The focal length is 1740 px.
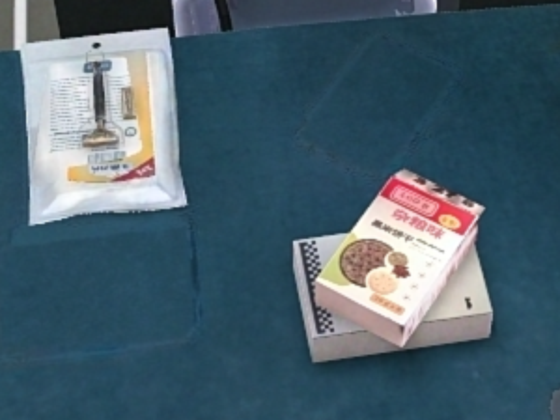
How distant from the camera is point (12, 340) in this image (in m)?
1.770

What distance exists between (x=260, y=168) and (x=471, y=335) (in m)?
0.307

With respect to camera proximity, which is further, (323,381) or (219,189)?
(219,189)

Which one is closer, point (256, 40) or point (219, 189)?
point (219, 189)

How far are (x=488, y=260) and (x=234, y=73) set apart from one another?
37.2 cm

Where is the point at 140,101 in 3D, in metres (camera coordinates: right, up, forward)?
(-0.154, 0.120, 1.936)

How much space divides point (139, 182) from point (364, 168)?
24.4 cm

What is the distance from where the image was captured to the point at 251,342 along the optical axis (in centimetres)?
176.3

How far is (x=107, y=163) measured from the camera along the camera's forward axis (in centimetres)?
188.8

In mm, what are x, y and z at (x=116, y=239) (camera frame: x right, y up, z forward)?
(-171, -31, 1840)

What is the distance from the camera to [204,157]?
190.1 cm

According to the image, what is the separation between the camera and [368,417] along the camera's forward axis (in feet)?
5.613

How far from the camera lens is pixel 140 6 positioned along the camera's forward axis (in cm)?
214.2

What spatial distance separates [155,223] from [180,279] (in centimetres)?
7.7

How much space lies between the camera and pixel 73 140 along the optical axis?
75.10 inches

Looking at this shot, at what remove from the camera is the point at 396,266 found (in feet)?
5.599
